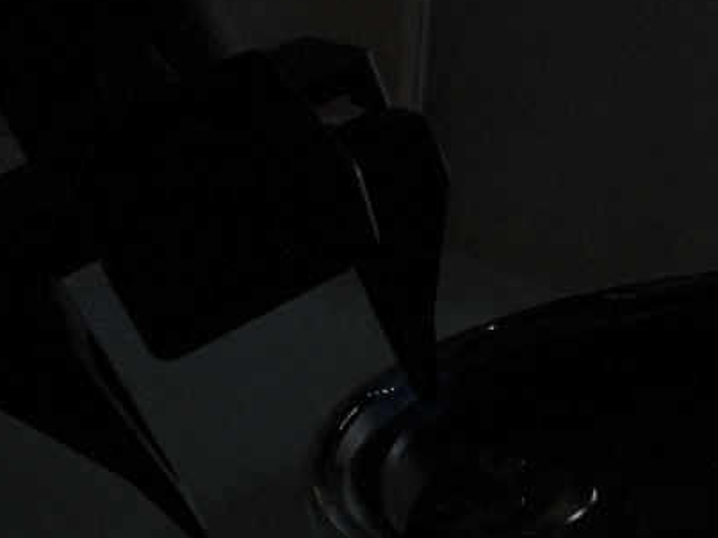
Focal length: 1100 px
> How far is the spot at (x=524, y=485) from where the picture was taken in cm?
38.2 cm
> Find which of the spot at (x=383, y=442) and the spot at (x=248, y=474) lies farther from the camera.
the spot at (x=248, y=474)
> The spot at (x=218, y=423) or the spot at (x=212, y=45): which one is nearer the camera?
the spot at (x=212, y=45)
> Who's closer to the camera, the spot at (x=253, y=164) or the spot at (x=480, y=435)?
the spot at (x=253, y=164)
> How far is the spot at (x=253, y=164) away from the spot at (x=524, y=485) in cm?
23.8 cm
